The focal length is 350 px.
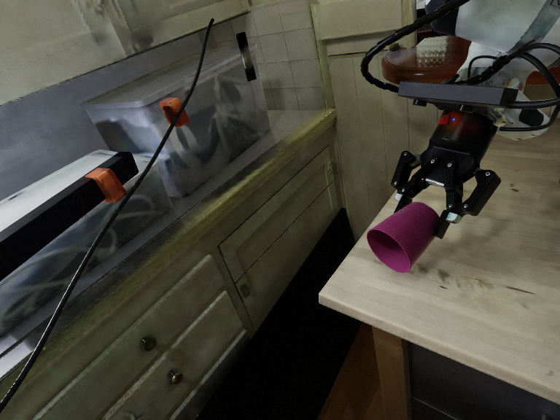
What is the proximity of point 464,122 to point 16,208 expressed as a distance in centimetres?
88.7

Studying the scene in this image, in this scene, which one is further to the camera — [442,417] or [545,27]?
[442,417]

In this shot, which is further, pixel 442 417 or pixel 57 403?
pixel 57 403

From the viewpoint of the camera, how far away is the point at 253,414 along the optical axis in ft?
3.144

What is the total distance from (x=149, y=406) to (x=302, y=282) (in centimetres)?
55.1

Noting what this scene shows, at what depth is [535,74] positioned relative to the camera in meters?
0.636

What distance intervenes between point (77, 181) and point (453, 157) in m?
0.459

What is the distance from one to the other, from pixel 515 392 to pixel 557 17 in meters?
0.435

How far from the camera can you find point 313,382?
120.8 cm

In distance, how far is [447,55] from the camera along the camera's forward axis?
78.8cm

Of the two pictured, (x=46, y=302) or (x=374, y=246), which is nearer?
(x=374, y=246)

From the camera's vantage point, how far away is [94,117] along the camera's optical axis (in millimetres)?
874

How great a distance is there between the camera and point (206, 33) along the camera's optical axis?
0.428 m

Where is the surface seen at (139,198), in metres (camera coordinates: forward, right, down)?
(0.775, -0.315, -0.025)

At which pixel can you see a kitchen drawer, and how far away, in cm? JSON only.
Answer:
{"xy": [128, 349], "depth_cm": 70.7}

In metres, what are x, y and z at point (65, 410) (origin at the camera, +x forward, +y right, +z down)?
(0.628, -0.391, 0.364)

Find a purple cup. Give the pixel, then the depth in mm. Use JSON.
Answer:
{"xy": [405, 237], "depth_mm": 448}

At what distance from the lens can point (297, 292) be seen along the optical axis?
1.108 meters

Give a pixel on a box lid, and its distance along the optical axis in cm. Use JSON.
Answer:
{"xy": [183, 71], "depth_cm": 92.4}

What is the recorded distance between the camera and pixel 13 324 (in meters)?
0.626
